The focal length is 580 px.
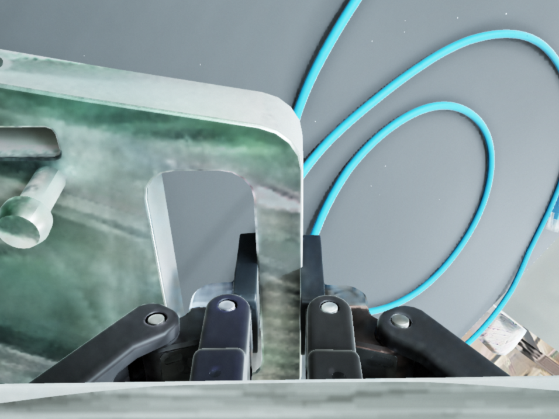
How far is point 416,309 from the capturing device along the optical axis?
0.15m

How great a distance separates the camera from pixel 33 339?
0.20 m

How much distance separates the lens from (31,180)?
0.15 metres

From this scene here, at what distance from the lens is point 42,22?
273 millimetres

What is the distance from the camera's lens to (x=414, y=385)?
1.9 cm

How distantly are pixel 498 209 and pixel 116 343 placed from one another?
0.51 metres

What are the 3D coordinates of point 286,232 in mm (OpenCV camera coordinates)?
(2, 7, 171)

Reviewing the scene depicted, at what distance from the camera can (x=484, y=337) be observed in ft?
2.93

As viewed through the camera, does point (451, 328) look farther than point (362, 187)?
Yes

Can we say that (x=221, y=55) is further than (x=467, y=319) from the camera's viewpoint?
No

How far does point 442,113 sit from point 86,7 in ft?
0.95

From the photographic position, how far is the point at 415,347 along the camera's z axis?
0.14 metres

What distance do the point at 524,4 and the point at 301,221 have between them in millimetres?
386

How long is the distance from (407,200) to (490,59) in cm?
13.1

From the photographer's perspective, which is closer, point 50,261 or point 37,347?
point 50,261

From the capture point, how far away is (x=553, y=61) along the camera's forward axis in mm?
510

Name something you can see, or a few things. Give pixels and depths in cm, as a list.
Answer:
- blue cable (552, 211): 63.9 cm

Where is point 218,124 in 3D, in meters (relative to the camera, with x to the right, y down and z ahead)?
(-0.016, -0.022, 0.150)
